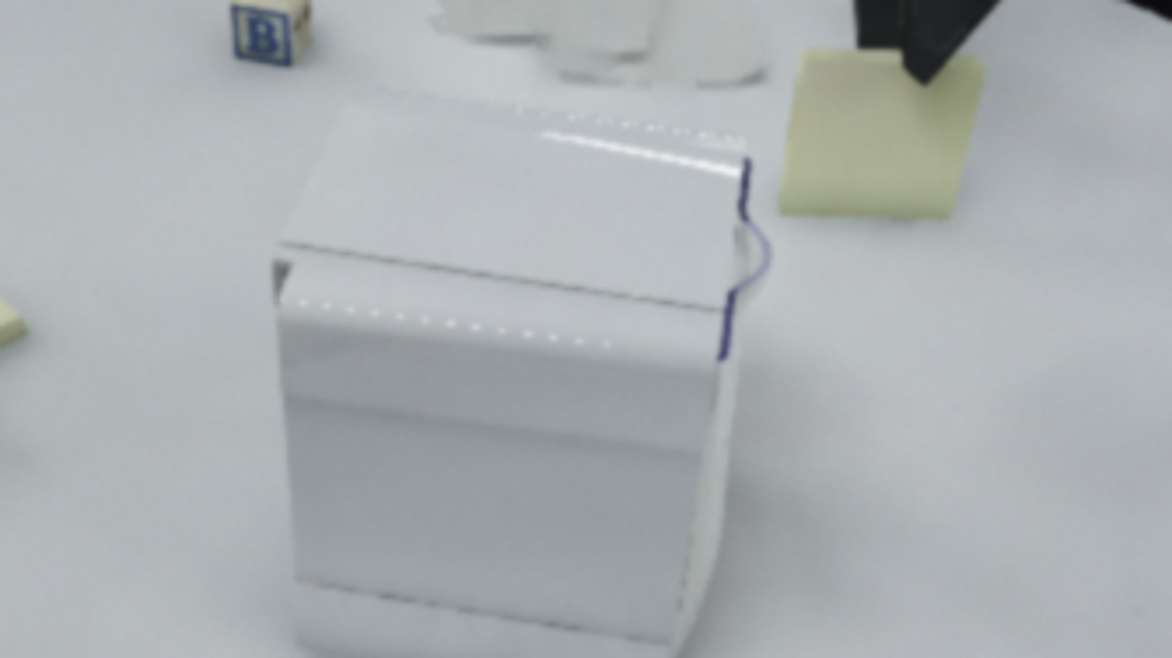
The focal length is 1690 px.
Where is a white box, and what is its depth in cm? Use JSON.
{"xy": [586, 439], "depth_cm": 45.9}
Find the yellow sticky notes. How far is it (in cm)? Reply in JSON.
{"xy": [904, 138], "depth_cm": 71.9}
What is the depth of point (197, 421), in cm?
60.4
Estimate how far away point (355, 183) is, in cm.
47.9
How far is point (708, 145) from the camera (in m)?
0.51
